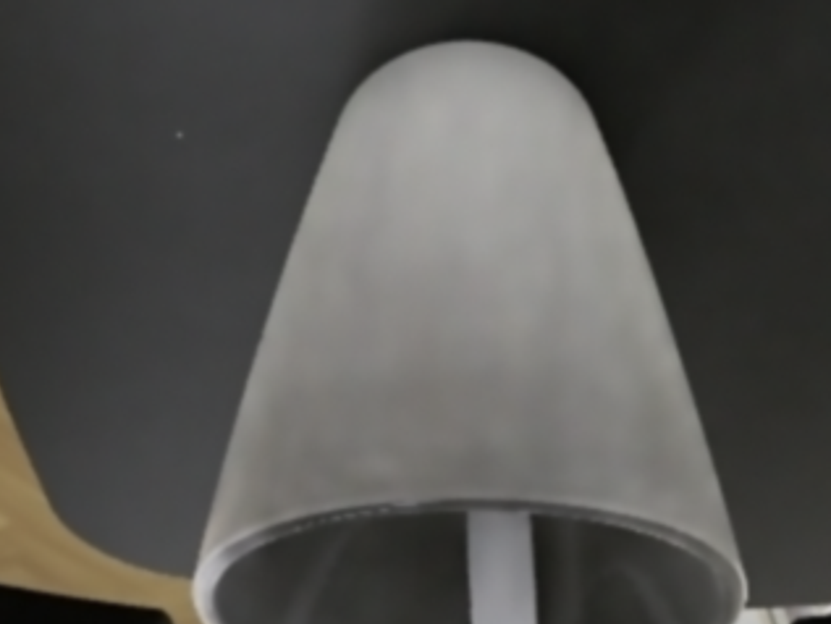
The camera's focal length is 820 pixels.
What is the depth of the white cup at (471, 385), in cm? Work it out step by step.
True span ~ 7.2 cm
Opposite edges: (225, 459), (670, 326)
Span in pixels = sqrt((670 - 225)**2 + (459 - 326)**2) = 464 px
Distance from the camera = focal length * true span / span in pixels = 820 * 7.2 / 464 = 12.7 cm
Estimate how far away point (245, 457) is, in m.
0.109
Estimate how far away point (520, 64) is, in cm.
18.3
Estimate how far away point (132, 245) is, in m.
0.231
